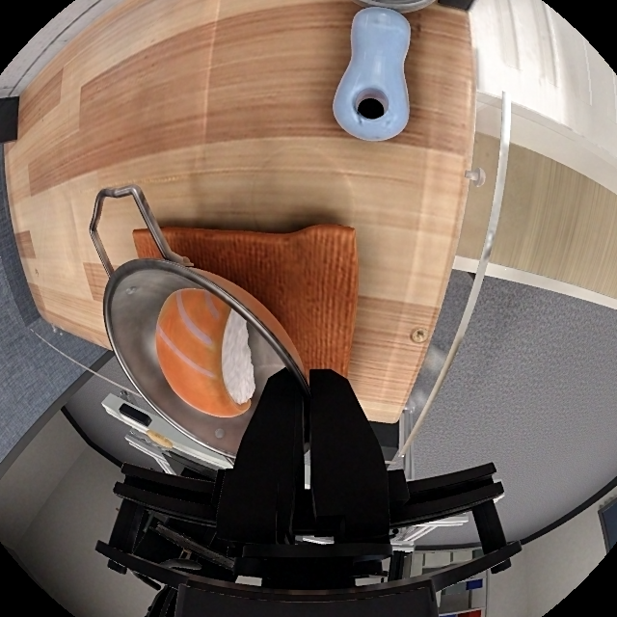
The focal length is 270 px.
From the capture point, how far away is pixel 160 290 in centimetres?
9.6

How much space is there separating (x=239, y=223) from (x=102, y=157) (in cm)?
9.7

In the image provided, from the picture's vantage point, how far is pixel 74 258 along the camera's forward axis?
14.0 cm

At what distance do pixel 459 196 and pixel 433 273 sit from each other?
0.102 feet

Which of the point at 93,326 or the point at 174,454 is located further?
the point at 174,454

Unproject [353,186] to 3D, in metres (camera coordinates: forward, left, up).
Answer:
(0.086, -0.016, 0.043)

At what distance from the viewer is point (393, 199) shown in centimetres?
8.5

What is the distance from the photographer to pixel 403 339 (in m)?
0.111

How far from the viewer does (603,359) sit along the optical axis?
60.7 centimetres

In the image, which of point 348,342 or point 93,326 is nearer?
point 348,342

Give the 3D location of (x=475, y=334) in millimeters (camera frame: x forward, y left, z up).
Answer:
(726, -528, -81)

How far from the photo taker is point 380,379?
12.5cm

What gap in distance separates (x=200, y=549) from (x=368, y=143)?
320 millimetres

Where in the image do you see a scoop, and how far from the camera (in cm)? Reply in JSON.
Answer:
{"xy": [383, 46], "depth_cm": 4.6}

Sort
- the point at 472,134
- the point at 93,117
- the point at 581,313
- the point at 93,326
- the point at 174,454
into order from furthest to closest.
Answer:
the point at 581,313, the point at 174,454, the point at 93,326, the point at 93,117, the point at 472,134

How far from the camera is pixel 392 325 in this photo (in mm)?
109

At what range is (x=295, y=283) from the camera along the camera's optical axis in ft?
0.323
